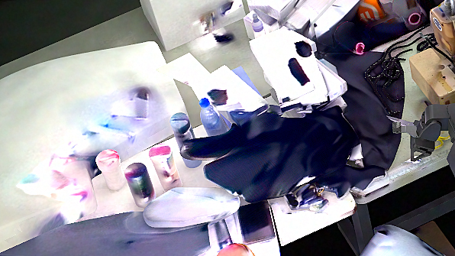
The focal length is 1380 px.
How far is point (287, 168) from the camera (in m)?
4.25
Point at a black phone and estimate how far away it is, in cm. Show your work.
Pixel: (259, 228)
Opposite edges: (239, 226), (271, 219)
Size in the image = √((271 − 239)² + (226 − 219)²) = 33 px
True size ≈ 9.9 cm
Distance from the camera = focal length × true size / size in the image = 1380 × 9.9 / 33 = 414.0 cm
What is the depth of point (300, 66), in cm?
434.4
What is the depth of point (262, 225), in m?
4.19
